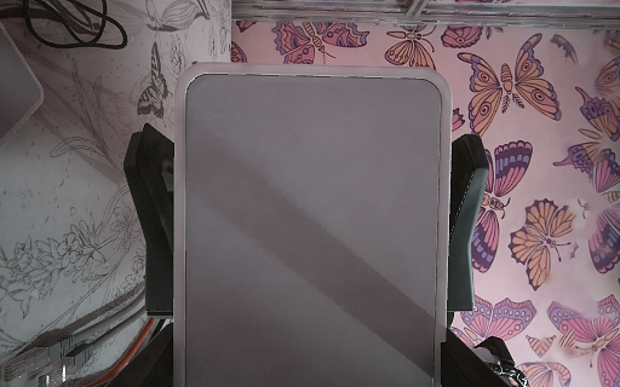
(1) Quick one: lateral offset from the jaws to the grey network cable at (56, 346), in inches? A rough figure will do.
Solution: 6 in to the left
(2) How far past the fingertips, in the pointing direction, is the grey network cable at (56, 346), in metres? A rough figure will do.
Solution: 0.07 m
